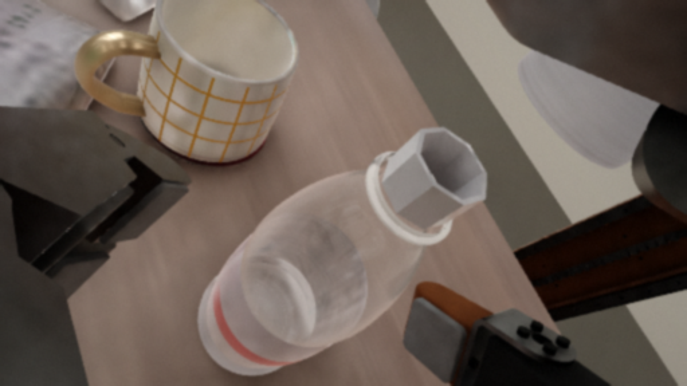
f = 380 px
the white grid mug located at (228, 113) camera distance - 0.218 m
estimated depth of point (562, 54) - 0.034 m
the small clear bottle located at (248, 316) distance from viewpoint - 0.145 m
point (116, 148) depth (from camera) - 0.100 m
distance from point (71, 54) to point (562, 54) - 0.274 m
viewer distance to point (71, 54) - 0.227 m
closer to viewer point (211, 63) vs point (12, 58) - point (12, 58)
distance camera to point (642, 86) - 0.030 m
